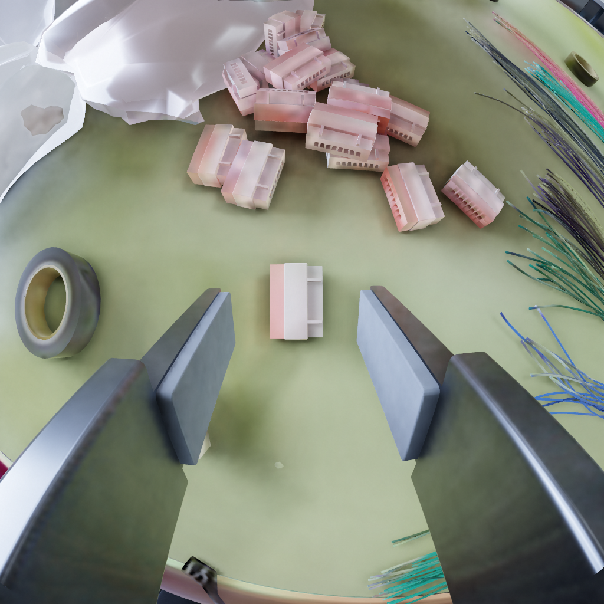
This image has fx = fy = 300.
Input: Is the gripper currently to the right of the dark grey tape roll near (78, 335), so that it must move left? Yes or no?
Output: yes
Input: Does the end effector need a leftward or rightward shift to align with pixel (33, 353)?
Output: left
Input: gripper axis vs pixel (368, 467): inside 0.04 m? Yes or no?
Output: no
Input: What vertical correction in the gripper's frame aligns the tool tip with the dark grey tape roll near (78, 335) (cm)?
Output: 2.1 down
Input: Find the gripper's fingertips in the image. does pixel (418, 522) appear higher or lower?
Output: lower
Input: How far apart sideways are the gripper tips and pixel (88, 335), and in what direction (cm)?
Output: 10.7 left
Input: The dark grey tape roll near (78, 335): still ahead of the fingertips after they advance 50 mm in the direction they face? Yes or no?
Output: no
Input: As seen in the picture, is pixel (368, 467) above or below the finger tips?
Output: below
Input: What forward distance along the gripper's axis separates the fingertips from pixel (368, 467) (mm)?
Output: 5
